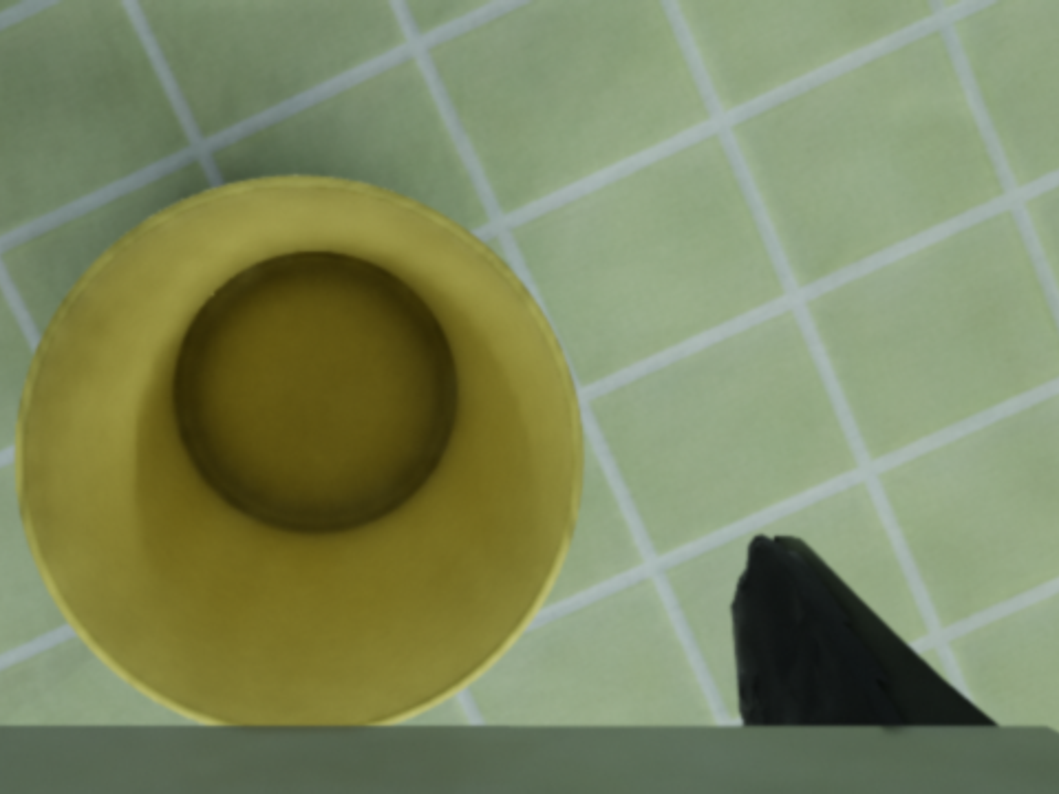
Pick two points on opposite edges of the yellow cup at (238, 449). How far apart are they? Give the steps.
True size ≈ 7.6 cm
Endpoints: (15, 449), (584, 449)
Apparent size = 584 - 15 = 569 px
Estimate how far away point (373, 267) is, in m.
0.25
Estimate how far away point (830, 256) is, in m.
0.27
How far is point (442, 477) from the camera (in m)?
0.25
